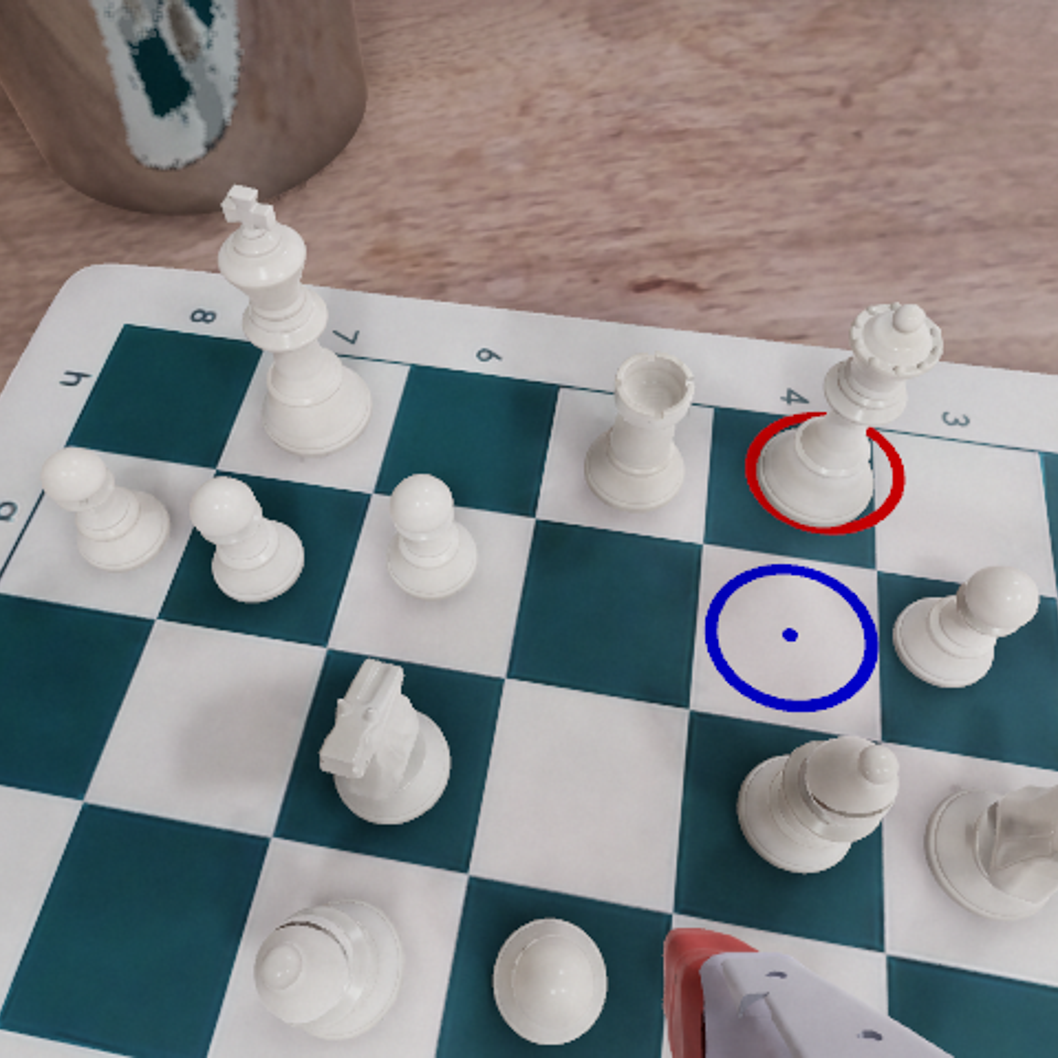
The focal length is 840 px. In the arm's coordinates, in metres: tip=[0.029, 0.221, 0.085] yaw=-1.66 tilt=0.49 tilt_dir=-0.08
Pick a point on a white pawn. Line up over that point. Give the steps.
White pawn: pixel (547, 988)
Going straight down, the gripper lands at: (526, 965)
Offset right in the image ≈ 0.003 m
Offset up in the image ≈ -0.003 m
Image right, in the arm's axes = (cos(yaw), sin(yaw)) = (cos(-1.66), sin(-1.66)) = (-0.089, -0.996)
Image up, in the arm's axes = (-sin(yaw), cos(yaw)) = (0.996, -0.089)
Move = offset right · image right + offset up · image up = 0.003 · (-0.089, -0.996) + (-0.003) · (0.996, -0.089) = (-0.003, -0.003) m
Goal = tip + move = (0.029, 0.221) + (-0.003, -0.003) = (0.026, 0.218) m
Distance to move = √((-0.003)² + (-0.003)²) = 0.004 m
Lined up to begin with (within 0.02 m)? 0.004 < 0.02, so yes
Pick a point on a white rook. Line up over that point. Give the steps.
White rook: pixel (644, 459)
Going straight down, the gripper lands at: (526, 965)
Offset right in the image ≈ 0.025 m
Offset up in the image ≈ 0.098 m
Image right, in the arm's axes = (cos(yaw), sin(yaw)) = (cos(-1.66), sin(-1.66)) = (-0.089, -0.996)
Image up, in the arm's axes = (-sin(yaw), cos(yaw)) = (0.996, -0.089)
Move = offset right · image right + offset up · image up = 0.025 · (-0.089, -0.996) + 0.098 · (0.996, -0.089) = (0.095, -0.034) m
Goal = tip + move = (0.029, 0.221) + (0.095, -0.034) = (0.124, 0.187) m
Distance to move = √(0.095² + (-0.034)²) = 0.101 m
Lined up to begin with (within 0.02 m)? 0.101 ≥ 0.02, so no
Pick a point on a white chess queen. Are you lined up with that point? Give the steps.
White chess queen: pixel (838, 468)
Going straight down, the gripper lands at: (526, 965)
Offset right in the image ≈ 0.067 m
Offset up in the image ≈ 0.095 m
Image right, in the arm's axes = (cos(yaw), sin(yaw)) = (cos(-1.66), sin(-1.66)) = (-0.089, -0.996)
Image up, in the arm's axes = (-sin(yaw), cos(yaw)) = (0.996, -0.089)
Move = offset right · image right + offset up · image up = 0.067 · (-0.089, -0.996) + 0.095 · (0.996, -0.089) = (0.089, -0.075) m
Goal = tip + move = (0.029, 0.221) + (0.089, -0.075) = (0.118, 0.146) m
Distance to move = √(0.089² + (-0.075)²) = 0.116 m
Lined up (within 0.02 m)? 0.116 ≥ 0.02, so no
